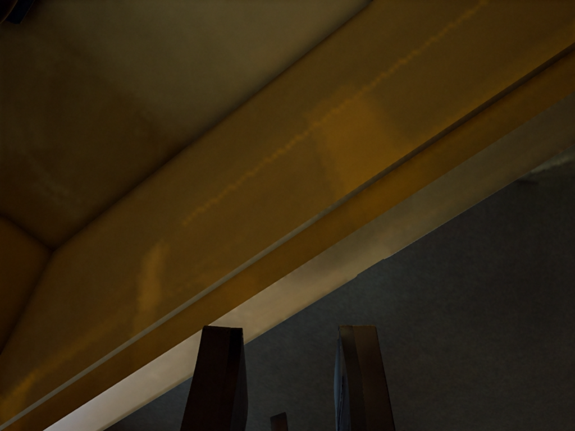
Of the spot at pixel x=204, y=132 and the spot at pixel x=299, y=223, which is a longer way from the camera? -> The spot at pixel x=204, y=132
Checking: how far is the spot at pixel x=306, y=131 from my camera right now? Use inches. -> 6.0 in
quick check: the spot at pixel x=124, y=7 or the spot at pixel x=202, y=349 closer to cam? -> The spot at pixel x=202, y=349
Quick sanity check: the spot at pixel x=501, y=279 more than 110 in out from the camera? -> No
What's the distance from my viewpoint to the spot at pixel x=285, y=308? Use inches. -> 4.6 in
